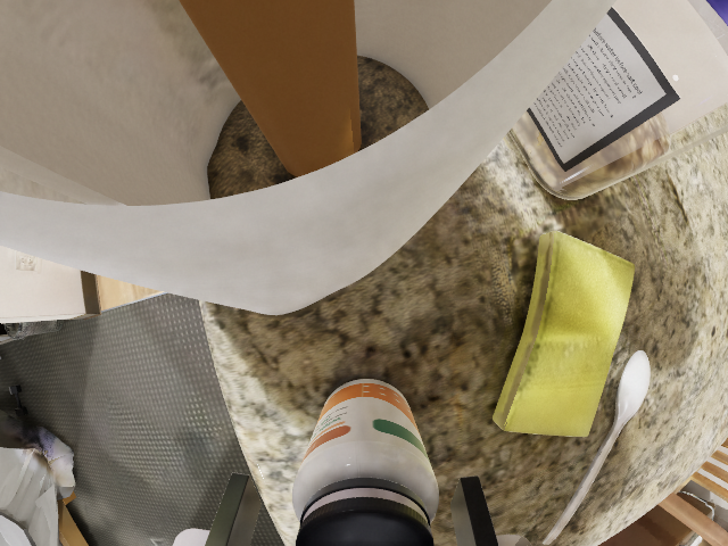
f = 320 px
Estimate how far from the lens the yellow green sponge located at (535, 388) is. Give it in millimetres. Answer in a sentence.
It's about 148mm away.
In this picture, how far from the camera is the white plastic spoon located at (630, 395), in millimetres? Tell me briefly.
Approximately 155mm.
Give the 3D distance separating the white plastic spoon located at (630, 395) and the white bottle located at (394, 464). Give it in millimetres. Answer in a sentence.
That's roughly 191mm.
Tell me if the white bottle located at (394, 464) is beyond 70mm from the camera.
Yes.
